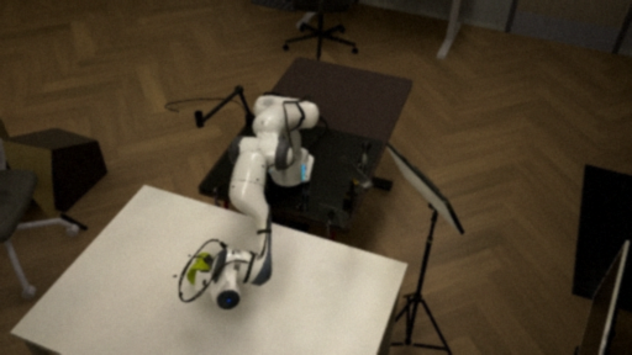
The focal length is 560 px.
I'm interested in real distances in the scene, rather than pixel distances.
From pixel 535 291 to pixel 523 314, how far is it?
0.177m

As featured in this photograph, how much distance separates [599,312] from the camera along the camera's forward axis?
243.7cm

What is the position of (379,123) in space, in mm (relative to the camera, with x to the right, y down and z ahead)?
(316, -267, 2786)

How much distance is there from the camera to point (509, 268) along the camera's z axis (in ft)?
10.133

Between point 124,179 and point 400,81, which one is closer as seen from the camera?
point 400,81

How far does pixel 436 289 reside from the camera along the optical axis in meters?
2.977

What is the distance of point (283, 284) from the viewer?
2090mm

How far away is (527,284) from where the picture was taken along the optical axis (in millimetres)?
3009

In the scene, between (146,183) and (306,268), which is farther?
(146,183)

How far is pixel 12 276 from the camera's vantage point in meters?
2.995

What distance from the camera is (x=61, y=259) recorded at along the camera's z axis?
308.7 centimetres

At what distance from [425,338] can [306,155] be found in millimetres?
1114

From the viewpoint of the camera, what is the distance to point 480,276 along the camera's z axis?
9.979 feet

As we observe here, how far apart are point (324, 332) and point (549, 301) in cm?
155.4

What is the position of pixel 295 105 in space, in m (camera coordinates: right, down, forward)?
(-0.076, -0.268, 2.086)

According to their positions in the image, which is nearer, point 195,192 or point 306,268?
point 306,268

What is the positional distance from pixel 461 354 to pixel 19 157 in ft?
8.323
